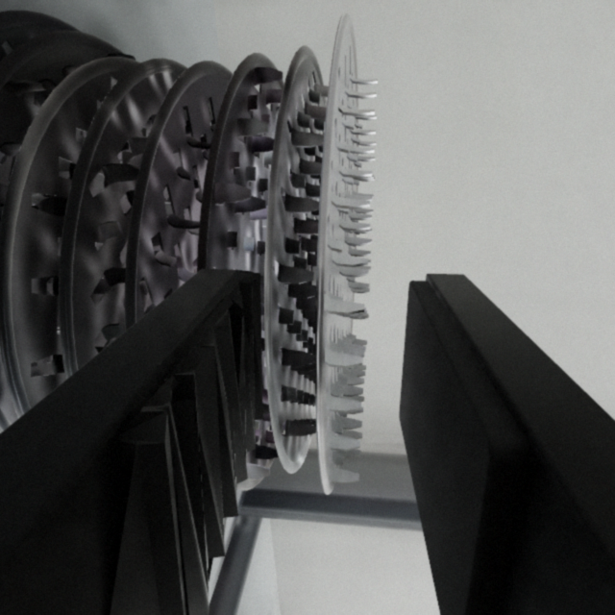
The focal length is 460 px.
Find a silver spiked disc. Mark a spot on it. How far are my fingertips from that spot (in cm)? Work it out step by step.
Where the fingertips would meet: at (331, 350), depth ≈ 8.2 cm
Silver spiked disc: at (336, 359), depth ≈ 8.6 cm
Ahead = object depth - fingertip depth = 8.6 - 8.2 = 0.4 cm
Right of the fingertips ≈ 0.1 cm
Down from the fingertips ≈ 0.2 cm
Distance = √(ahead² + right² + down²) = √(0.4² + 0.1² + 0.2²) = 0.5 cm
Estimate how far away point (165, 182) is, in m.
0.09
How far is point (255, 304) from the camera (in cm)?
7.7
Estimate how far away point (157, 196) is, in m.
0.09
